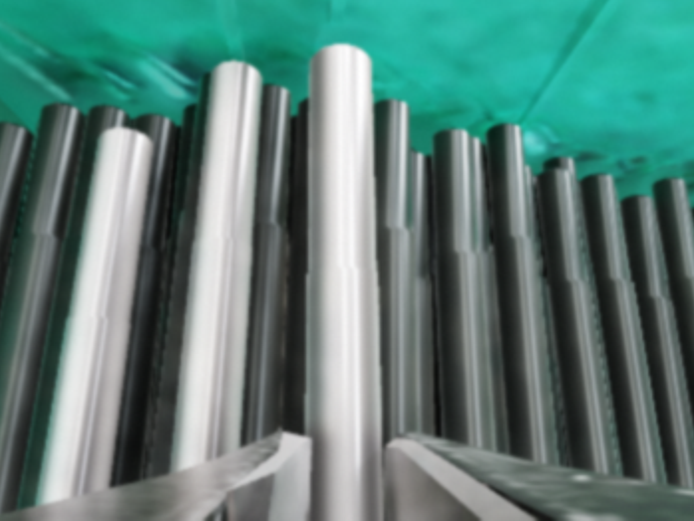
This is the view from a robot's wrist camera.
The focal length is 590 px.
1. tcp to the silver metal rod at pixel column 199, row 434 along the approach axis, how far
About 0.006 meters.
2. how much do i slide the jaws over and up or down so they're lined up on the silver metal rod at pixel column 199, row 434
0.021 meters to the left; 0.007 meters down.
